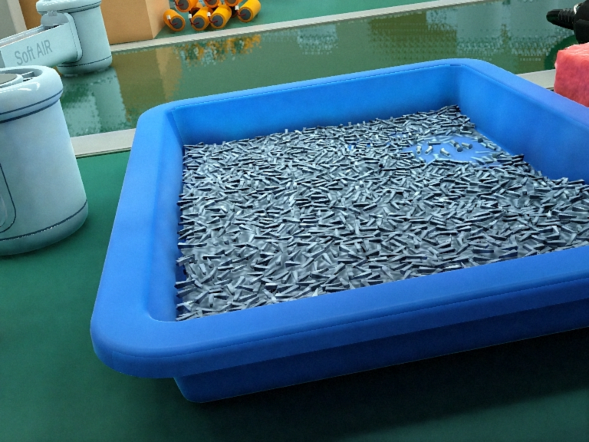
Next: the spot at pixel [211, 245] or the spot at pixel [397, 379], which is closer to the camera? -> the spot at pixel [397, 379]
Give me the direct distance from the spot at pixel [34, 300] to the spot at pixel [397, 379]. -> about 130mm
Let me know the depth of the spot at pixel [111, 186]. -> about 316mm
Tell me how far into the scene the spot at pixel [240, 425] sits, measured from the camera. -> about 157mm
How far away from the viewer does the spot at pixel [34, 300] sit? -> about 224mm
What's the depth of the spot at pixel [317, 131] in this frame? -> about 330mm
